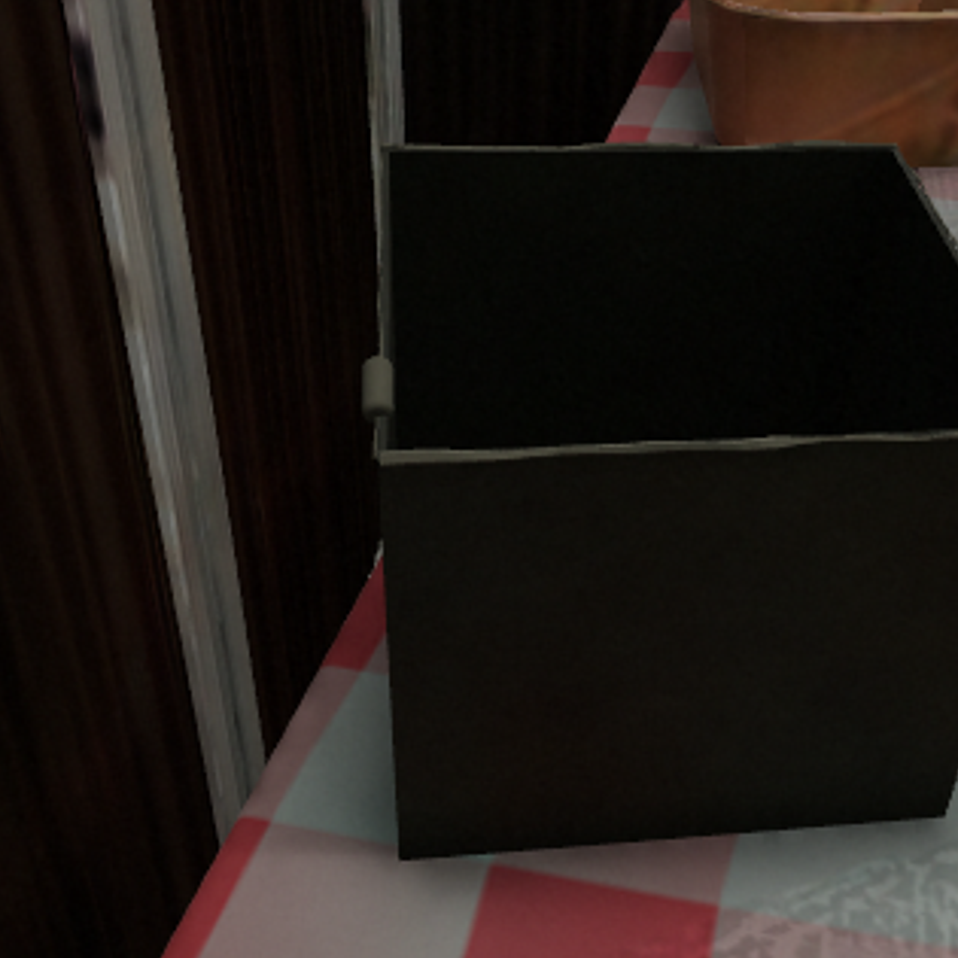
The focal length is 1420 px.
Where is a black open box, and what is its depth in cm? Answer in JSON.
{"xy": [792, 600], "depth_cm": 21.4}
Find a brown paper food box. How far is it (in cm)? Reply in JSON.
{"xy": [892, 47], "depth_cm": 44.7}
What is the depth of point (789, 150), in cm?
28.4
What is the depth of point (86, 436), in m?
0.626
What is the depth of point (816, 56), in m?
0.449
